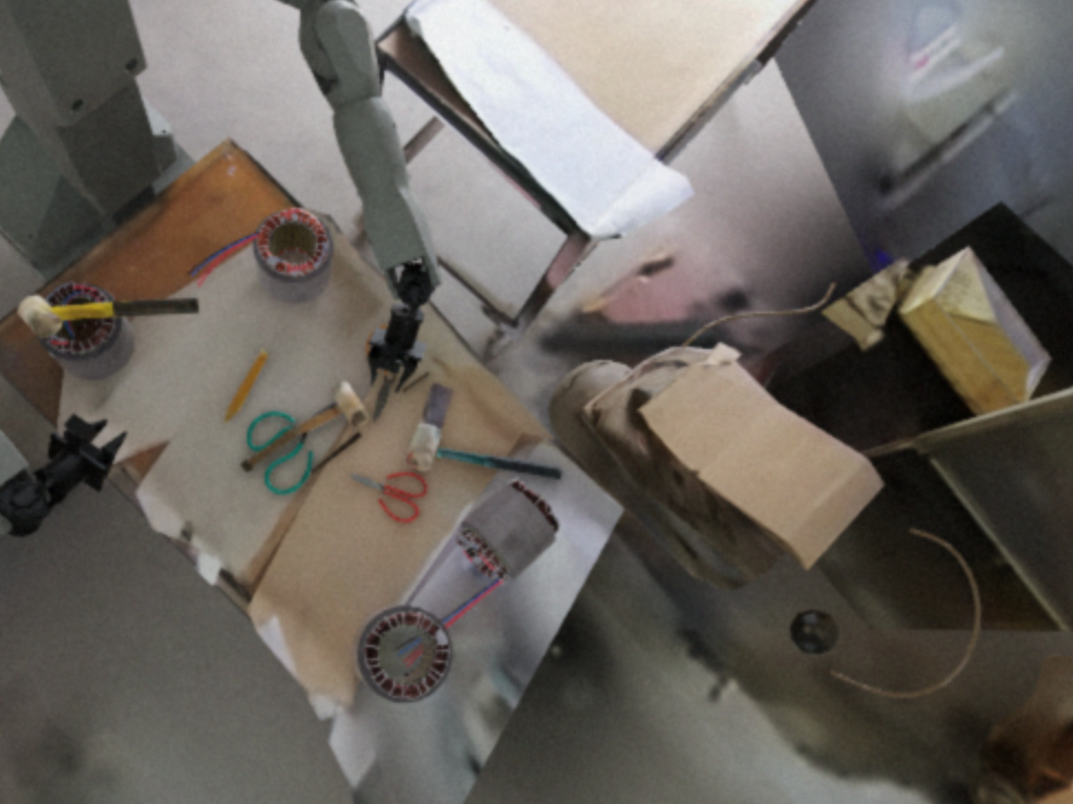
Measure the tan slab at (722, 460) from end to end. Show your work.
Physical size: about 64.1 cm
Edges: (631, 369), (818, 556)
Apparent size = sqrt((818 - 631)^2 + (556 - 369)^2) = 264 px
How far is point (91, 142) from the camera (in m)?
1.770
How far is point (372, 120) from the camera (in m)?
1.536
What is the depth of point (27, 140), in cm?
215.2
